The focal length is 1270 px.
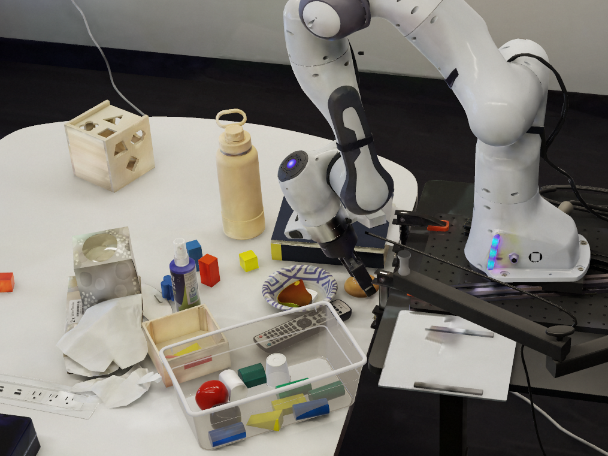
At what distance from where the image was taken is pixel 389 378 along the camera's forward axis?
2141 millimetres

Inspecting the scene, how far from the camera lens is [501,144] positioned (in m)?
2.073

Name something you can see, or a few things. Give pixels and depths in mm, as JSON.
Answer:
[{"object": "purple spray bottle", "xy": [182, 299], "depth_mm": 2486}, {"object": "wooden shape sorter cube", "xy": [108, 157], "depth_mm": 2891}, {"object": "clear storage bin", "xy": [305, 332], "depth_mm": 2394}, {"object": "white tray", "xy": [437, 355], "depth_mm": 2181}, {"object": "white crumpled paper", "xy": [88, 343], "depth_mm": 2386}, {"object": "beige water bottle", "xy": [236, 167], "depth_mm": 2655}]

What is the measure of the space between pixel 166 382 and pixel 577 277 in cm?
77.4

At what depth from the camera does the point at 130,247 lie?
8.034ft

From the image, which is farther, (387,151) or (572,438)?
(387,151)

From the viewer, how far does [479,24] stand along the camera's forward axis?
2088 mm

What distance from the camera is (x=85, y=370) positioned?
93.99 inches

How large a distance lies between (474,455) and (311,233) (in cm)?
105.2

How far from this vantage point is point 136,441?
226.3 cm

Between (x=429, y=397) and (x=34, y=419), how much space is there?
137.4 cm

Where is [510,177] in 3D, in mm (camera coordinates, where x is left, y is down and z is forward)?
(-352, -87, 2179)

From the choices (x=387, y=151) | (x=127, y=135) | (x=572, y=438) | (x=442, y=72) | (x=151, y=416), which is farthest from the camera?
(x=387, y=151)

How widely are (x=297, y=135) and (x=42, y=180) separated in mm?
622

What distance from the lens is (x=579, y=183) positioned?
423.8 cm

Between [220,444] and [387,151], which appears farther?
[387,151]

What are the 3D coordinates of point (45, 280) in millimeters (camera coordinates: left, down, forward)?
(543, 110, 2680)

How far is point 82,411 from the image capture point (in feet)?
7.662
